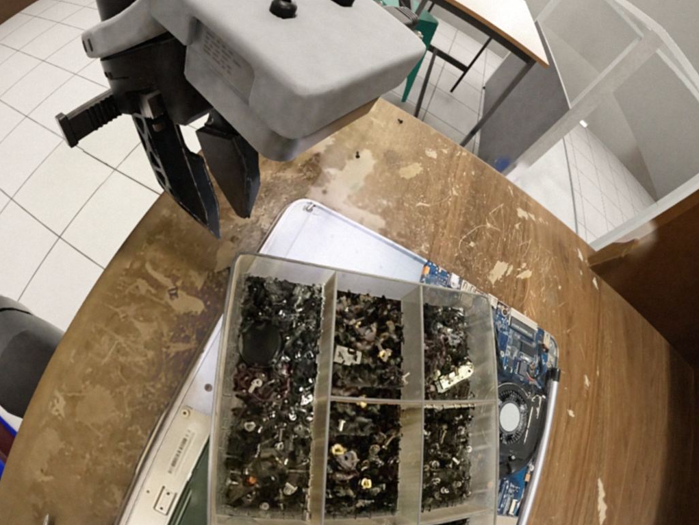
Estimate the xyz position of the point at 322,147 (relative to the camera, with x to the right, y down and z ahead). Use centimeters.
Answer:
(-2.0, -8.7, 25.0)

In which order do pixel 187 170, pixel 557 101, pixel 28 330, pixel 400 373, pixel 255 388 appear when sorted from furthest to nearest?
pixel 557 101 → pixel 28 330 → pixel 400 373 → pixel 255 388 → pixel 187 170

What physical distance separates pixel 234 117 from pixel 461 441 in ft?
0.608

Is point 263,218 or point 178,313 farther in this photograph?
point 263,218

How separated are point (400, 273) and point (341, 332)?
0.065 m

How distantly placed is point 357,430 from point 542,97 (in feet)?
4.779

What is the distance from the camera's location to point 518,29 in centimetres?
81.3

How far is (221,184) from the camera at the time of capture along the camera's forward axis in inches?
6.36

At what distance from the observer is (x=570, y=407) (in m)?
0.234

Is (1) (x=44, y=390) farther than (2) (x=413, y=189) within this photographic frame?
No

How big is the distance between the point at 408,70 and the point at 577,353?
299 mm

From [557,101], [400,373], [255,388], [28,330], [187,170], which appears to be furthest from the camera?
[557,101]

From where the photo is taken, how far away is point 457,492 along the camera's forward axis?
0.153 meters

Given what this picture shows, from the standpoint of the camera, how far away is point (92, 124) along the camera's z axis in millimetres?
94

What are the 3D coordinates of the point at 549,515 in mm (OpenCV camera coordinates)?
(158, 200, 187)

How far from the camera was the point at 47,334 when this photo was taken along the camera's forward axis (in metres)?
0.210

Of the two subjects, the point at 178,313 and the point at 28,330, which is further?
the point at 28,330

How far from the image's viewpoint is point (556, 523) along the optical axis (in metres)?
0.185

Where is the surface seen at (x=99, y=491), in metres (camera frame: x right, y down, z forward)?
(-0.127, 0.117, 0.114)

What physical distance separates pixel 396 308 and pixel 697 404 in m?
0.617

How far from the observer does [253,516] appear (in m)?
0.123

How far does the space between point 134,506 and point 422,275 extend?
0.708 ft

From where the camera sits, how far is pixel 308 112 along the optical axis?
0.056 meters
